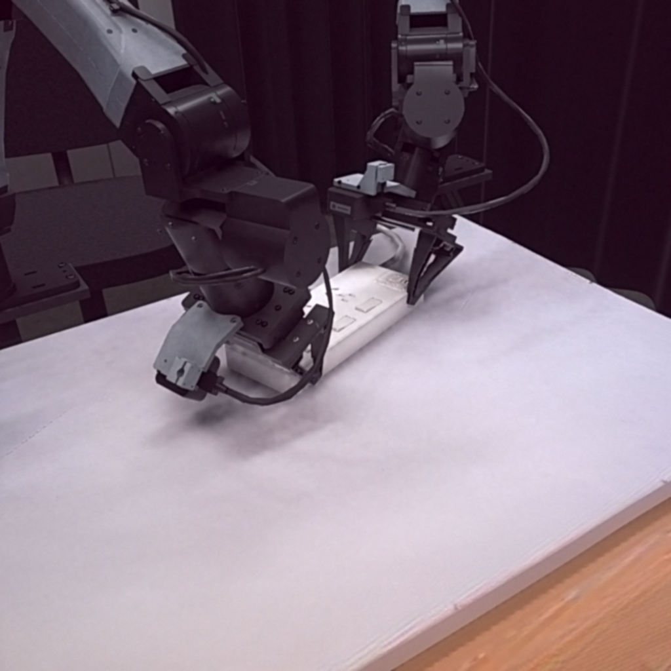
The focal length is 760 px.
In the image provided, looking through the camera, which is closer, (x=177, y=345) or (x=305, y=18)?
(x=177, y=345)

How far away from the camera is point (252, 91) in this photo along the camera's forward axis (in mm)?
2460

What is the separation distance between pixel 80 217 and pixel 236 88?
0.957 m

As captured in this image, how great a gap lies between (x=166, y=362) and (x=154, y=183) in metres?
0.157

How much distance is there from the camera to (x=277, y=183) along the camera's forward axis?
536mm

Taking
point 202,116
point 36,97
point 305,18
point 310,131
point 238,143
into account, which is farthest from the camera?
point 310,131

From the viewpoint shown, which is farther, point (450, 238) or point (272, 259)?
point (450, 238)

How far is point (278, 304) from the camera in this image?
63.0 centimetres

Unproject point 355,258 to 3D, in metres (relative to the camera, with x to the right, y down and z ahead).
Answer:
(0.022, -0.086, 0.847)

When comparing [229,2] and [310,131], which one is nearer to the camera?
[229,2]

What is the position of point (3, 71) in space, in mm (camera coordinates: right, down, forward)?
(-297, -237, 677)

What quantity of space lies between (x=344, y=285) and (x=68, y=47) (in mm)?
361

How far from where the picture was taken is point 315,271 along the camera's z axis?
0.554 metres

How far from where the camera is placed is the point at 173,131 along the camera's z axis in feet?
1.686

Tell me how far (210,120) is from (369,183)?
0.228 m

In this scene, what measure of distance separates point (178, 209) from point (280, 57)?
6.505 feet

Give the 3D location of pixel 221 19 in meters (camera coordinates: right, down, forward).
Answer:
(-0.337, -0.932, 2.229)

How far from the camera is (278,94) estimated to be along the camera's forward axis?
7.996ft

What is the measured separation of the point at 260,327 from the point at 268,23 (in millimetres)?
1952

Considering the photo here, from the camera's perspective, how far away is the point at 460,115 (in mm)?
703

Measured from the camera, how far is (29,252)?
1.409m

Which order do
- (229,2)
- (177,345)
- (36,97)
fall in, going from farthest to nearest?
1. (229,2)
2. (36,97)
3. (177,345)

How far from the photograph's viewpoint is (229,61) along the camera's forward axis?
2286 millimetres
